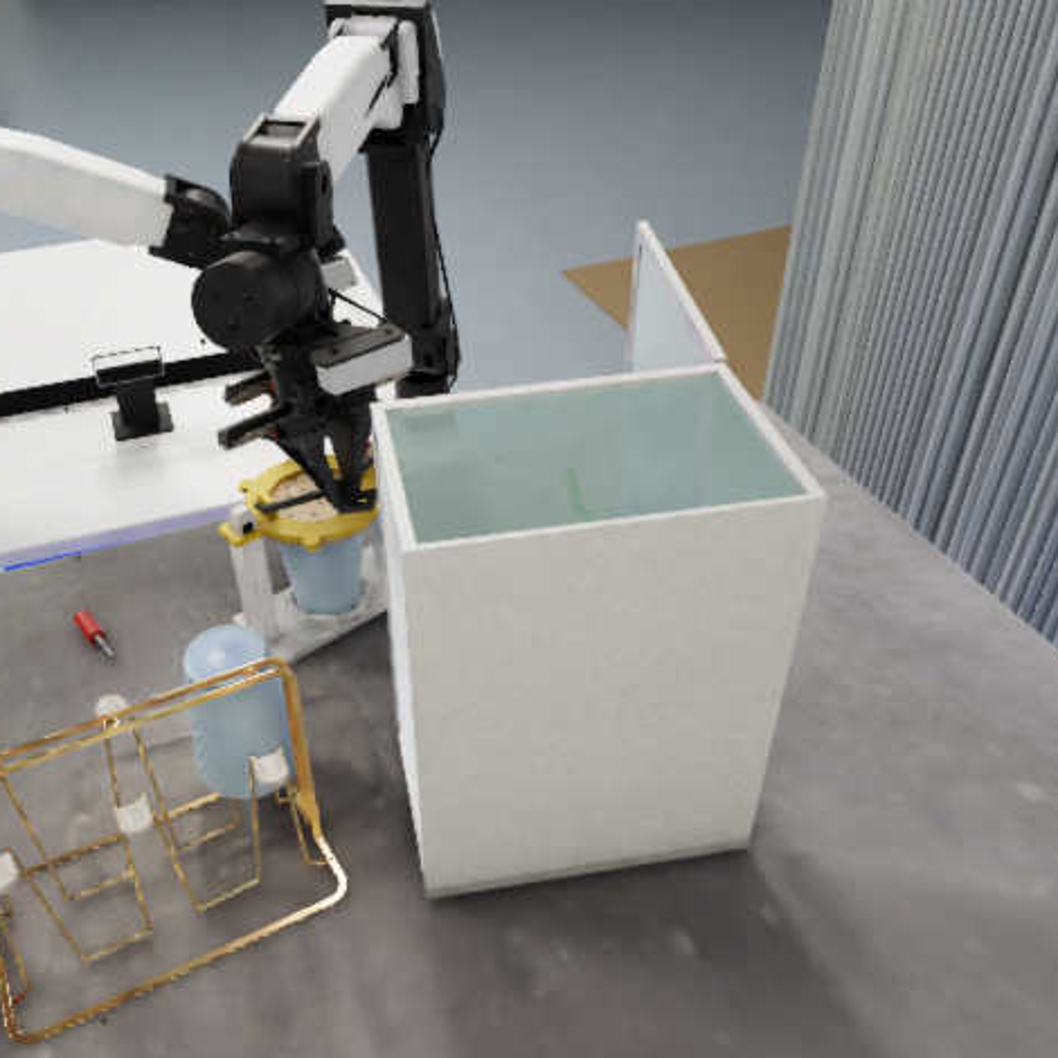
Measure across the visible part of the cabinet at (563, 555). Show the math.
True span ≈ 25.3 cm
Opposite edges: (385, 584), (823, 513)
Span in the image = √((823 - 385)² + (584 - 513)²) = 444 px
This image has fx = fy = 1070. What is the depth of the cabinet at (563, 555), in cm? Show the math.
Distance from the camera = focal length × true span / span in the image = 1070 × 25.3 / 444 = 61.0 cm
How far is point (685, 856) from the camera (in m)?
0.746
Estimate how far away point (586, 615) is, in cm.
59.2
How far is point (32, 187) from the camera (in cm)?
88.3
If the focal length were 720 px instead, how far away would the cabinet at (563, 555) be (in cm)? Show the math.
Distance from the camera = focal length × true span / span in the image = 720 × 25.3 / 444 = 41.0 cm
